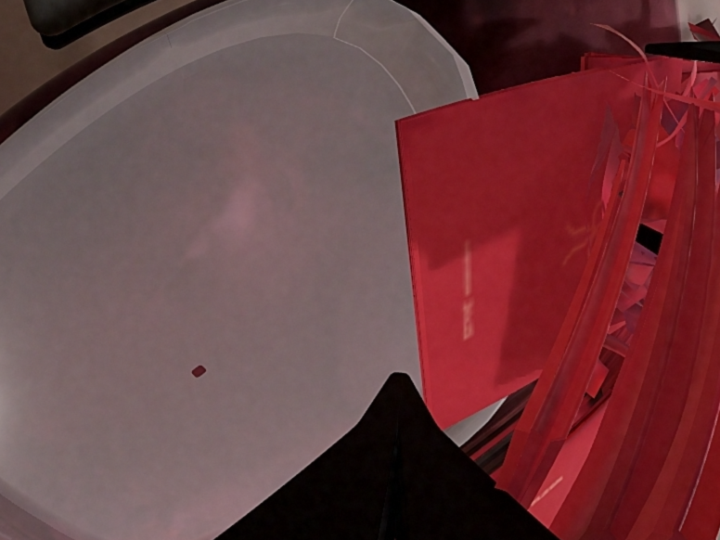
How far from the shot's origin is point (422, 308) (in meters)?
0.152

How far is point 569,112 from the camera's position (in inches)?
5.37

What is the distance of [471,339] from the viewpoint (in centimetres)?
16.5

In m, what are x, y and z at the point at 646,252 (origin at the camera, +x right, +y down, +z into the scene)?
(0.130, -0.008, 0.167)

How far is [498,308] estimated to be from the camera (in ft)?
0.535

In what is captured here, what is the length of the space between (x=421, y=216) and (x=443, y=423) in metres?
0.099

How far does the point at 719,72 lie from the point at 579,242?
149mm

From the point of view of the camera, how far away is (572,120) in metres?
0.138

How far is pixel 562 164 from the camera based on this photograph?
0.474 feet

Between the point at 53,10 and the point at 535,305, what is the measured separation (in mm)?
707

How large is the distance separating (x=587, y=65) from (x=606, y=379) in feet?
0.636

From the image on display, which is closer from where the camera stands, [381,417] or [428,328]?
[381,417]

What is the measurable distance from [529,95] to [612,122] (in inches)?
1.43

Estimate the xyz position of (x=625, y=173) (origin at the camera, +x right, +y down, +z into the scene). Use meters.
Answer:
(0.112, -0.042, 0.156)

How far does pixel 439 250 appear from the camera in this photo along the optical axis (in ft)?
0.470

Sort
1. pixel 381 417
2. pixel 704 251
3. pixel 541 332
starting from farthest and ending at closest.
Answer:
pixel 541 332, pixel 381 417, pixel 704 251

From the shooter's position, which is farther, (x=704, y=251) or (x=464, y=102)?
(x=464, y=102)

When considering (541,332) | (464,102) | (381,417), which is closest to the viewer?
(381,417)

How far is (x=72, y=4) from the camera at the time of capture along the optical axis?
17.71 inches

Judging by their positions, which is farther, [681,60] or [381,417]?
[681,60]

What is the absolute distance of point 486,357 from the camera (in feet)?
0.566

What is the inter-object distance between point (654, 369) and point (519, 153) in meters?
0.110

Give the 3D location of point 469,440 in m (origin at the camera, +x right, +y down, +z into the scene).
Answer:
(0.060, 0.095, 0.223)
